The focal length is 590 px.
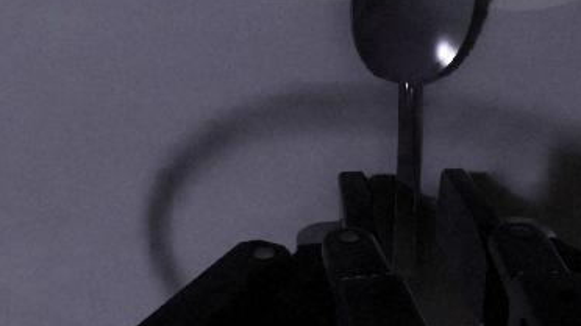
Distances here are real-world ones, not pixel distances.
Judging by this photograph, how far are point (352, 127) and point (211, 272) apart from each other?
81mm

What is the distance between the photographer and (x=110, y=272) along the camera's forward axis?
0.198 m

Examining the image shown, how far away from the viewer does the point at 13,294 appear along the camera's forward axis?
20.1 centimetres

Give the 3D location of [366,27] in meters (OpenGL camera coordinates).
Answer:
(0.022, 0.039, -0.170)

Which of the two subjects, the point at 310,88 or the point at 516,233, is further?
the point at 310,88

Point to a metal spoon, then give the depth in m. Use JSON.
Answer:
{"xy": [397, 13], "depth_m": 0.172}

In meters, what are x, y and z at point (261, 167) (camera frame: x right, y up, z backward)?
(-0.009, -0.001, -0.186)

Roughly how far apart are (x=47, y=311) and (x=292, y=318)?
0.118m

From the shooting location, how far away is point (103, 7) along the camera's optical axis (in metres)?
0.175

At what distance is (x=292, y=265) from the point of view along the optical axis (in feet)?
0.399

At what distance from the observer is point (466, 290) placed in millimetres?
144

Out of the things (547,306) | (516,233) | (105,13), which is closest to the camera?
(547,306)

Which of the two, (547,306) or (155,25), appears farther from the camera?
(155,25)

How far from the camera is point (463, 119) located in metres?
0.181

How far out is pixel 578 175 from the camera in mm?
188

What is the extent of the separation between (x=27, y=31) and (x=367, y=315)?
0.444 ft

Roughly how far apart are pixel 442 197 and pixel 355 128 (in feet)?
0.112

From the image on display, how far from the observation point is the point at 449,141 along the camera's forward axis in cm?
18.3
